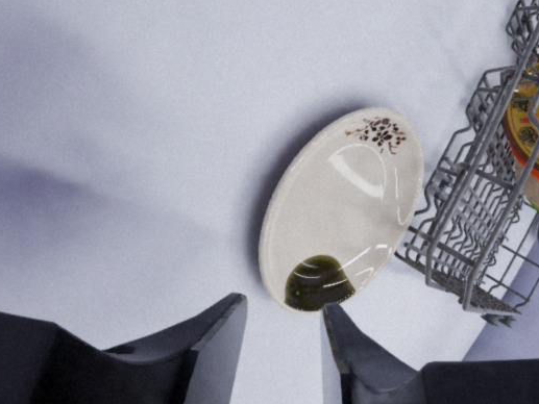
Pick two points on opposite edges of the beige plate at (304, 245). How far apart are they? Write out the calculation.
True size ≈ 14.7 cm
Edges: (289, 312), (391, 109)
Size in pixels = √((391 - 289)² + (312 - 109)²) = 227 px
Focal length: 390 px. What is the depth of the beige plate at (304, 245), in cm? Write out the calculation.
Distance = focal length × true size / size in pixels = 390 × 14.7 / 227 = 25.3 cm
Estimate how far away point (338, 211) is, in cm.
26.9
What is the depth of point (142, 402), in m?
0.059
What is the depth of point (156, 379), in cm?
6.5
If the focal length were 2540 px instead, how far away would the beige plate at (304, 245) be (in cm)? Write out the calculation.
Distance = focal length × true size / size in pixels = 2540 × 14.7 / 227 = 164.5 cm
